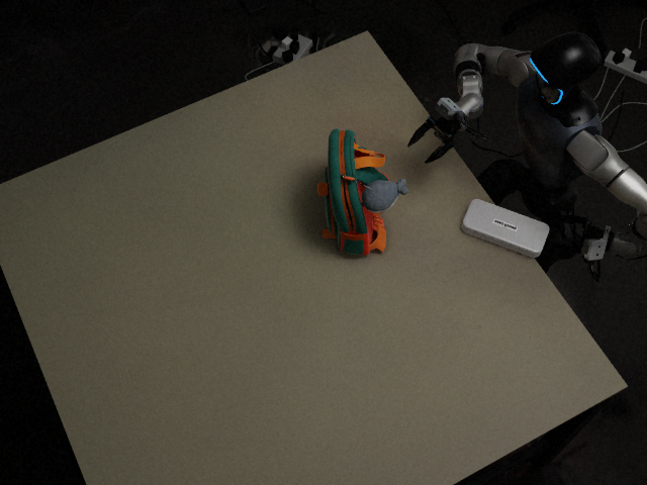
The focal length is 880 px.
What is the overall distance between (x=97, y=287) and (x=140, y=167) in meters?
0.349

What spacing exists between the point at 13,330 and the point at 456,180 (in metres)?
1.515

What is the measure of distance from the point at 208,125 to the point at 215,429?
0.823 meters

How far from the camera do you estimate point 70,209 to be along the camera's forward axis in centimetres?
220.6

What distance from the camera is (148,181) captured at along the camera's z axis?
2245 millimetres

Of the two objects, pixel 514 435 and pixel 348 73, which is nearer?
pixel 514 435

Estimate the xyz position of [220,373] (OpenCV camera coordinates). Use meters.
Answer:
(-0.232, 0.297, 1.997)

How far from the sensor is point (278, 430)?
193.3 cm

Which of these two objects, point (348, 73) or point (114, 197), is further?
point (348, 73)

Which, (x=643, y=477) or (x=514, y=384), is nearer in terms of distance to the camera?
(x=514, y=384)

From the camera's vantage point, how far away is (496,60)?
2.122m

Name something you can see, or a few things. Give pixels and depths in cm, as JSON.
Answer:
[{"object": "white pencil case", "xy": [501, 229], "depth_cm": 214.0}]

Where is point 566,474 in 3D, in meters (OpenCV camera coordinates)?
(0.732, 0.698, 2.654)

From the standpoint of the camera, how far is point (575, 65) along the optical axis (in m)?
1.799

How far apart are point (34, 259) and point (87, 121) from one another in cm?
126.2

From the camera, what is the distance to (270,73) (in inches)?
94.92

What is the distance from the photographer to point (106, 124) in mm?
3281

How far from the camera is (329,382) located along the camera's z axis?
78.18 inches
